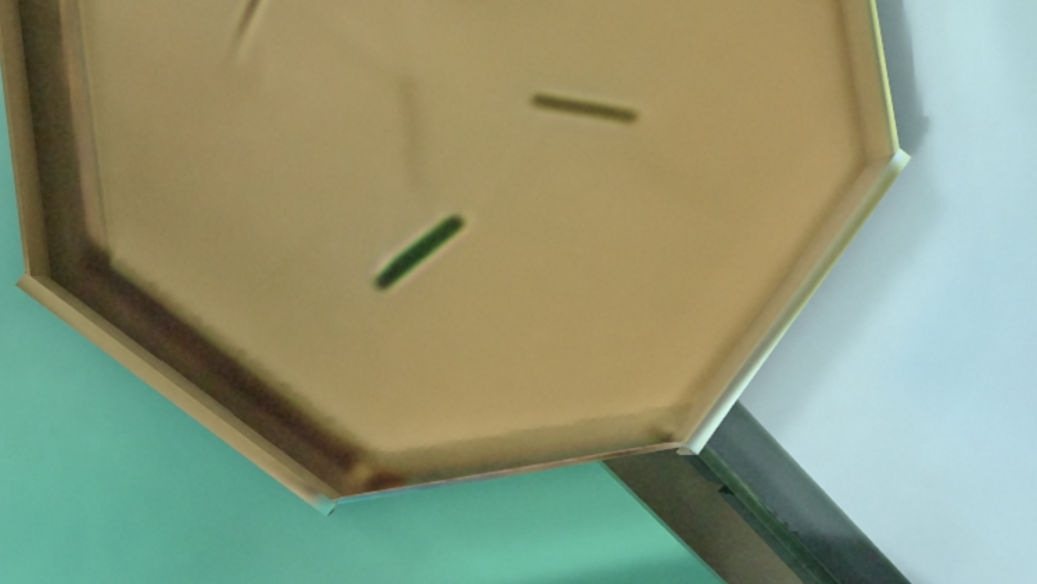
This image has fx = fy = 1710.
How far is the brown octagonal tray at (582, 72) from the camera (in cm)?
62.4
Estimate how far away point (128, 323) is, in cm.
61.1
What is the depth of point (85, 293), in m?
0.610
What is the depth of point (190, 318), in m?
0.614
